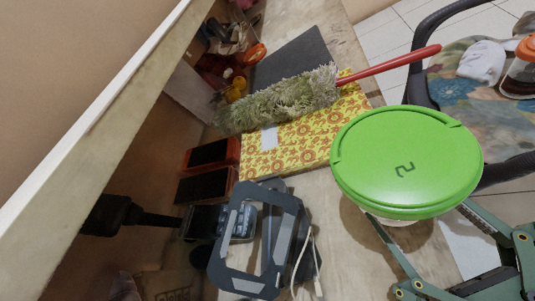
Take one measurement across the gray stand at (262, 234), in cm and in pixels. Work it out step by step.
Actual size ≈ 20.4 cm
Edge pixels: (243, 295), (281, 179)
Size in pixels = √((281 - 243)² + (295 - 179)²) = 122 px
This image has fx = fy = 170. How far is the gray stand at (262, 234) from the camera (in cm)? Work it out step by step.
Depth = focal length × actual size / size in pixels = 170 × 20.4 / 122 = 28.4 cm
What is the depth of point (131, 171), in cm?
44.6
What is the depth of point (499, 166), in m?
0.404
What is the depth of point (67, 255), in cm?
32.7
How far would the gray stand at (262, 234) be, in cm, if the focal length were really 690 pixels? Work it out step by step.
Depth = focal length × actual size / size in pixels = 690 × 20.4 / 122 = 115.4 cm
